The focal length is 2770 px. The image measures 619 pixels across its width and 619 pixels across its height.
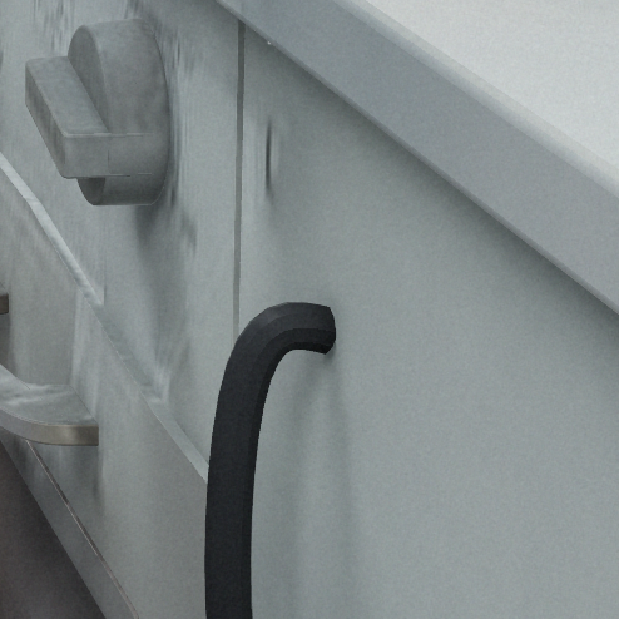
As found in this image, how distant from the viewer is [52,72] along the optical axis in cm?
61.9

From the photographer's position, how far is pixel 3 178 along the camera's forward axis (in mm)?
754

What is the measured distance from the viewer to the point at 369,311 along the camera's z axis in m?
0.485

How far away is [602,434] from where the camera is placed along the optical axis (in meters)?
0.394

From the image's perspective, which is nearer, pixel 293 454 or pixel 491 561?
pixel 491 561

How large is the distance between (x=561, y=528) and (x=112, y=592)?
272 millimetres

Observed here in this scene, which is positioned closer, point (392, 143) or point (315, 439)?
point (392, 143)

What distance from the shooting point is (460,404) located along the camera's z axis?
0.446m

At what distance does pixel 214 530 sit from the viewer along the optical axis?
1.676ft

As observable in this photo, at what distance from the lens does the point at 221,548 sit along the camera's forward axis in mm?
512

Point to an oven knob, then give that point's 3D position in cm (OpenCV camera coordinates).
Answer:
(112, 82), at (-4.2, -4.9, 59.6)

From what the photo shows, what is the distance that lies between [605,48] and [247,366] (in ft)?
0.352

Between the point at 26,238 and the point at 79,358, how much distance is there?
5.9 cm

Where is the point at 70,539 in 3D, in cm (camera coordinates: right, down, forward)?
(-6.1, 5.9, 70.5)

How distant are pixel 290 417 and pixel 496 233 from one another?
0.388ft

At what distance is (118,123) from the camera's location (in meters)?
0.596

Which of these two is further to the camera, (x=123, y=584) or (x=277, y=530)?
(x=123, y=584)

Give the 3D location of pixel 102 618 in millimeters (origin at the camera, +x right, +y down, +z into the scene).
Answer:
(-52, 78, 697)
